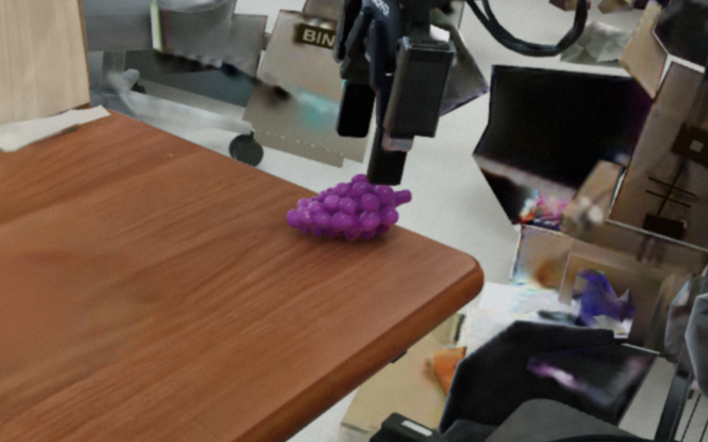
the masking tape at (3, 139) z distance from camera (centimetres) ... 94.7
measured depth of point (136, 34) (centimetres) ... 254.5
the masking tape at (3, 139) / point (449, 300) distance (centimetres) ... 33.4
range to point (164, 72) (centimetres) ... 259.0
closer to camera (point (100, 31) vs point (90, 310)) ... point (90, 310)
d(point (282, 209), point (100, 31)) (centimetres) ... 165.8
